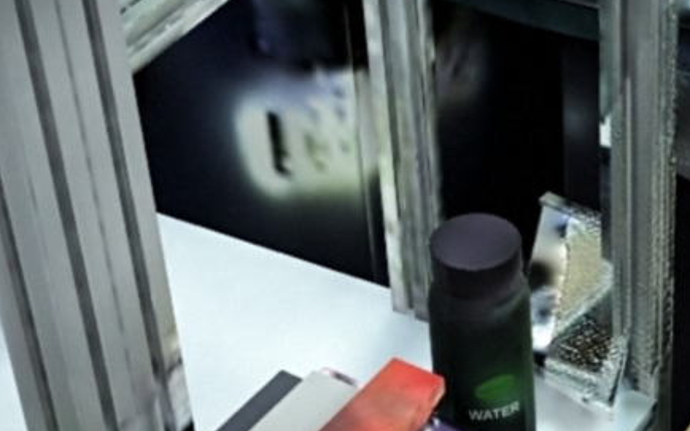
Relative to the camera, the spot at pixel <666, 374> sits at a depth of 1.71 meters.
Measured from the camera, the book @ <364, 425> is 1.42 meters away.
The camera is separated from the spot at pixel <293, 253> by 2.74 meters.
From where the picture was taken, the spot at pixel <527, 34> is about 2.87 meters away.
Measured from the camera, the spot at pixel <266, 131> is 2.64 meters away.
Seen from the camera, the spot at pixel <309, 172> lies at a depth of 2.63 meters.
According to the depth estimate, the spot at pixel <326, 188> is 2.63 meters from the camera.
